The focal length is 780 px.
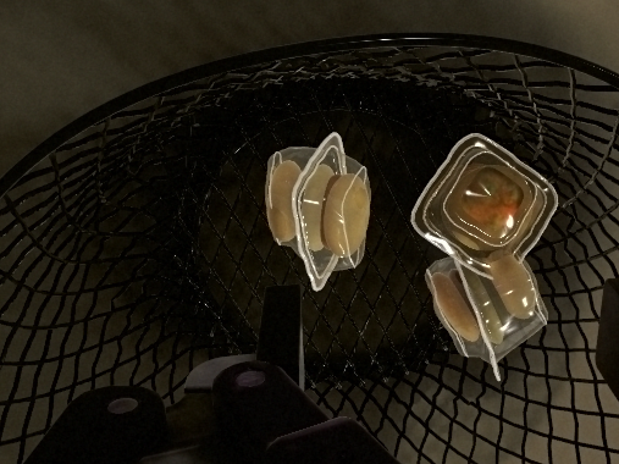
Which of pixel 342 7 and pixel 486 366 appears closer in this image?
pixel 342 7

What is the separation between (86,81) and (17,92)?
22 mm

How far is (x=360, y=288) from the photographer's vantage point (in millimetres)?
274

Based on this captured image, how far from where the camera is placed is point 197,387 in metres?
0.128

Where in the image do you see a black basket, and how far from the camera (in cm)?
[540, 53], 14.0 cm

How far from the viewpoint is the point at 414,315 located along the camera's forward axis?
0.935 feet

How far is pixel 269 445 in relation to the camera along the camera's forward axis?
10.0cm

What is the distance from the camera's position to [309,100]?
0.251m

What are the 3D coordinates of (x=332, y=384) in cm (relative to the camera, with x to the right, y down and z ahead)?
(0.9, 5.8, 29.3)

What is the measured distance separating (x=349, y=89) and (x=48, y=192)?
10.6cm

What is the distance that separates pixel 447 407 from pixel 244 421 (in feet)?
0.686

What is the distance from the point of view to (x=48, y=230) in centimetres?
19.2

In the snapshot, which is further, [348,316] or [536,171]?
[348,316]

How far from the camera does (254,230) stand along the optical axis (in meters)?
0.271

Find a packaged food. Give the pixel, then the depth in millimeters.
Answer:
[488, 224], 232 millimeters

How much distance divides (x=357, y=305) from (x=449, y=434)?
56 mm

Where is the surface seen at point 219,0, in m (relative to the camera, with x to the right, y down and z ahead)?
(-0.027, -0.070, 0.241)

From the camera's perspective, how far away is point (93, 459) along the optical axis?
0.100 m

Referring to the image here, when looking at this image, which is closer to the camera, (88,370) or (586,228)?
(586,228)
